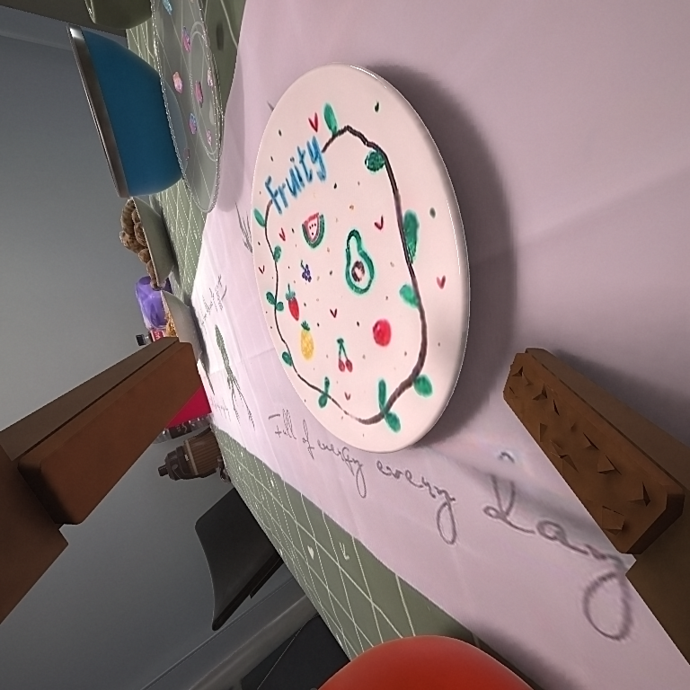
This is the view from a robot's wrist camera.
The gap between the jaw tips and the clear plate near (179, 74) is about 0.291 m.
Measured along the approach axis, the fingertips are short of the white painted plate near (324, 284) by 0.070 m.
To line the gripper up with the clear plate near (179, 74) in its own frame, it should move 0.138 m left and 0.125 m up.
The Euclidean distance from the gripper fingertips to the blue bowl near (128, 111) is 0.307 m.
